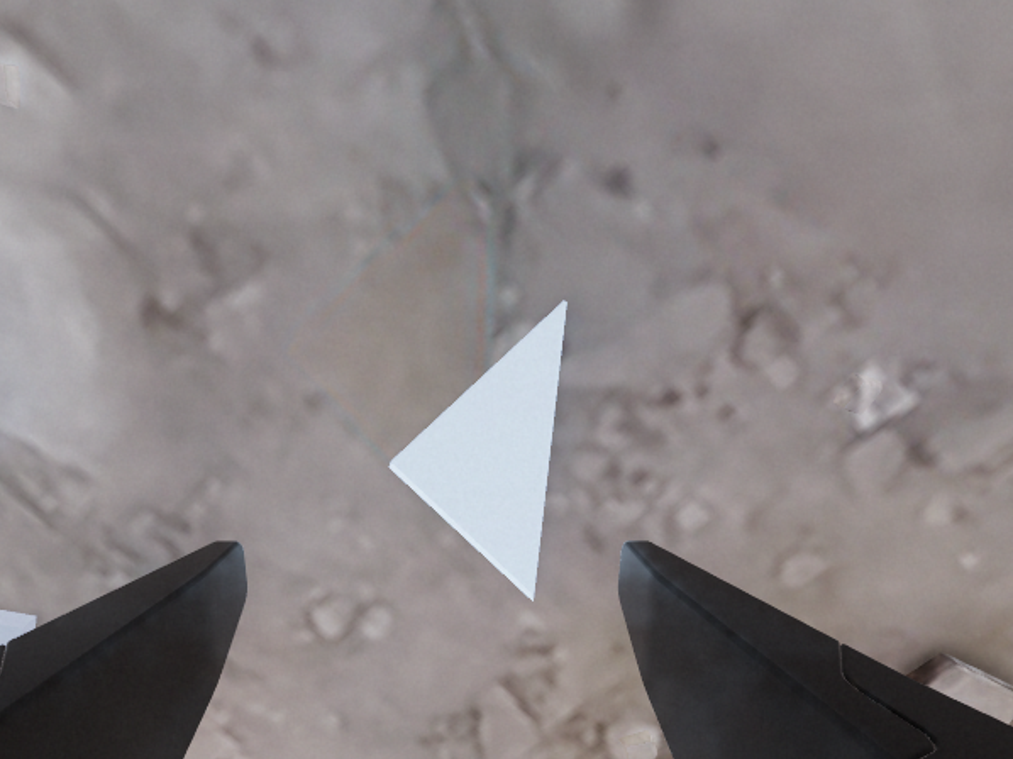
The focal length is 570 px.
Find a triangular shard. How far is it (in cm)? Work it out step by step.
Location: (449, 468)
Edge pixels: (418, 436), (550, 451)
Span in the image = sqrt((550 - 418)^2 + (451 - 436)^2) = 133 px
Actual span ≈ 3.1 cm
Distance = focal length * actual span / span in the image = 570 * 3.1 / 133 = 13.3 cm
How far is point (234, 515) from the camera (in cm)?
14.5
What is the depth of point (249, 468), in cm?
14.2
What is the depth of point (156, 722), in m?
0.07
